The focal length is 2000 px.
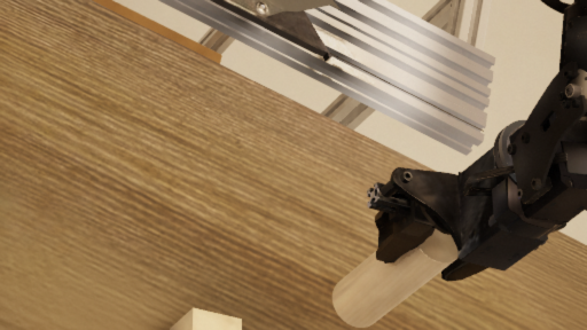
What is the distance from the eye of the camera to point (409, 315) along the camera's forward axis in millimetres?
1173

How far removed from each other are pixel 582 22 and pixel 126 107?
324 mm

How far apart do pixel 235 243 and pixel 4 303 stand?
15.2 centimetres

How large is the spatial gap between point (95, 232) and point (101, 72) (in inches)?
4.06

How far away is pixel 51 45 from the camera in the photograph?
3.723ft

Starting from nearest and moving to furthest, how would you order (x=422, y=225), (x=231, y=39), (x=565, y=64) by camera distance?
(x=565, y=64) < (x=422, y=225) < (x=231, y=39)

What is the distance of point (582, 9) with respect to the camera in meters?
0.928

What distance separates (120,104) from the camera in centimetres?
114.0

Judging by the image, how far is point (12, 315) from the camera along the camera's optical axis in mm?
1043

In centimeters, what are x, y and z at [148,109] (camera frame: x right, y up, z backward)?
(-8.3, 3.2, -114.8)

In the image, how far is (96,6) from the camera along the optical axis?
1164 mm

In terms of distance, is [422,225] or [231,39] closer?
[422,225]

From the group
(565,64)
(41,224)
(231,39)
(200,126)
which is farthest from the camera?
(231,39)

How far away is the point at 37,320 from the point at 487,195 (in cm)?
25.3

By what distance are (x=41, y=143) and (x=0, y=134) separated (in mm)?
24

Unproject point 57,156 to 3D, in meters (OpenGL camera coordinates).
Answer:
(-0.130, 0.005, -1.103)

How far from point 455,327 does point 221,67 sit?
20.7cm

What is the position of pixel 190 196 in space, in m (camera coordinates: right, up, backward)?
(-0.058, -0.018, -1.135)

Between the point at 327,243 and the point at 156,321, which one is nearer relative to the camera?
the point at 156,321

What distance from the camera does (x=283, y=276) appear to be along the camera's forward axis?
1141 mm

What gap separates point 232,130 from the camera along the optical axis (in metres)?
1.171

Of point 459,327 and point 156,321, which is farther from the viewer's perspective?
point 459,327

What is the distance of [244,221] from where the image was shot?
114.5 cm
